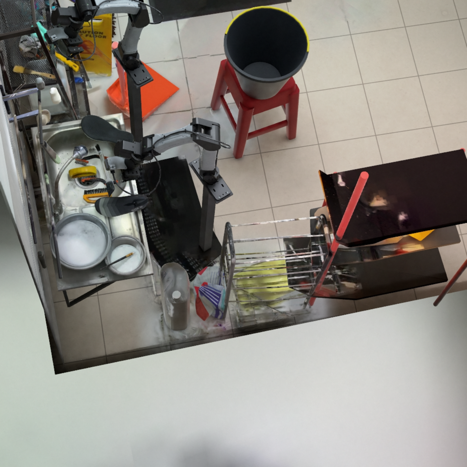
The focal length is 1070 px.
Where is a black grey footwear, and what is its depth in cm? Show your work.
Position in the image: (108, 208)
Endpoints: (95, 207), (147, 204)
Span in pixels = sqrt((147 - 95)^2 + (207 - 204)^2) = 52 px
Physical span: about 20.9 cm
Distance = focal length * physical span / span in pixels = 1070 * 20.9 / 52 = 430.1 cm
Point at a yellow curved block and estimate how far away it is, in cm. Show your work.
Position in the image: (89, 169)
Endpoints: (68, 174), (96, 170)
Span in pixels = sqrt((96 - 68)^2 + (174 - 170)^2) = 28 px
Physical span: about 11.4 cm
Distance = focal length * physical span / span in pixels = 1070 * 11.4 / 28 = 435.6 cm
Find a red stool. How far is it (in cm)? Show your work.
Position in the image: (224, 84)
Endpoints: (210, 104), (296, 124)
Span in pixels = sqrt((296 - 210)^2 + (124 - 104)^2) = 88 px
Physical span: about 45.5 cm
Distance = focal length * physical span / span in pixels = 1070 * 45.5 / 88 = 553.2 cm
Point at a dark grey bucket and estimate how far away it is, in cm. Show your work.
Position in the image: (270, 46)
Endpoints: (248, 9), (285, 82)
Span in pixels = sqrt((285 - 248)^2 + (82 - 9)^2) = 82 px
Physical span: about 35.9 cm
Distance = focal length * physical span / span in pixels = 1070 * 35.9 / 82 = 468.5 cm
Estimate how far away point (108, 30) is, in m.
4.99
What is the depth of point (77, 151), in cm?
408.6
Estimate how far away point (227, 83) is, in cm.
497.3
